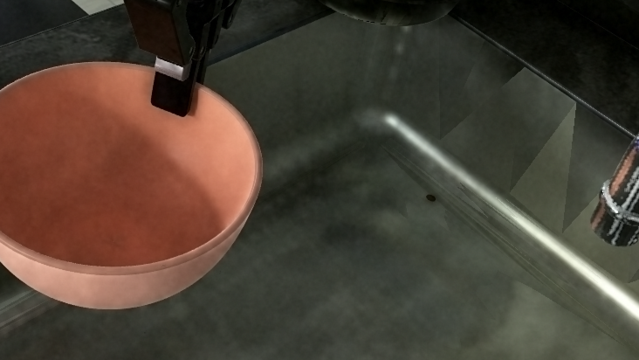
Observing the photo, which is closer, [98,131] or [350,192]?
[98,131]

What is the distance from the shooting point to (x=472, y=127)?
79.4 cm

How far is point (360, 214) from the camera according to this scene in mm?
788

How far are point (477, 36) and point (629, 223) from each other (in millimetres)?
465

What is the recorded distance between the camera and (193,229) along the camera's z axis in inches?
20.82

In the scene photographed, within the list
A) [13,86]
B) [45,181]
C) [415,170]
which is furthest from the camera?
[415,170]

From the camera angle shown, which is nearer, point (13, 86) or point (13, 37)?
point (13, 86)

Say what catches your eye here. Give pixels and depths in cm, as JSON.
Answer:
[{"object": "pink bowl", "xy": [71, 175], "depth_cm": 53.8}]

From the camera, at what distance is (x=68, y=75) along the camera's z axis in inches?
20.34

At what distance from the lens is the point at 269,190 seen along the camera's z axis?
784 millimetres

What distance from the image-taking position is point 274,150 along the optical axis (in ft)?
2.604

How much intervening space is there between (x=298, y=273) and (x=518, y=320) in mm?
174

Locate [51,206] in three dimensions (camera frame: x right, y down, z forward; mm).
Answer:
(-150, 15, 527)

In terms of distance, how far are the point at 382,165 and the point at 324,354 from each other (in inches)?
8.23

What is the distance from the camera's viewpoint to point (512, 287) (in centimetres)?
75.5

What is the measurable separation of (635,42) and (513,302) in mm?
226

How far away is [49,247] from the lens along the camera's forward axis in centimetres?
51.1

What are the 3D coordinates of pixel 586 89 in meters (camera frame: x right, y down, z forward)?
(0.203, -0.069, 0.716)
